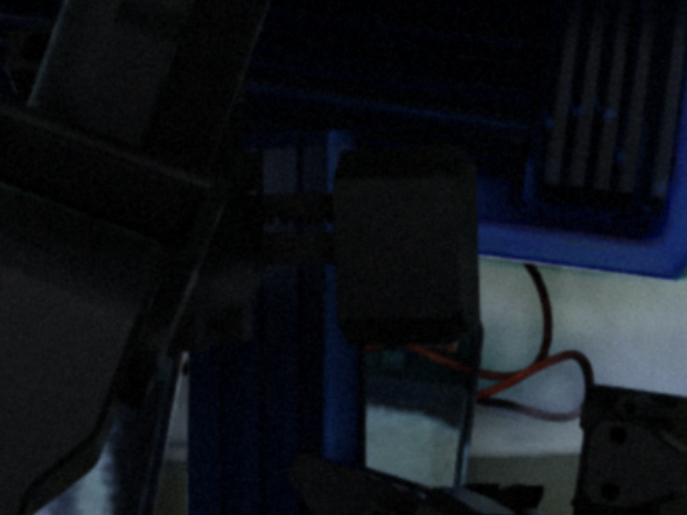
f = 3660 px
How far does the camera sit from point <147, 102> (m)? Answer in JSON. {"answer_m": 1.038}
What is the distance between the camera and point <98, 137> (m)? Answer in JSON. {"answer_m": 1.041}
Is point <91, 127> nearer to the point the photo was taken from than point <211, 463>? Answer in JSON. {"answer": true}
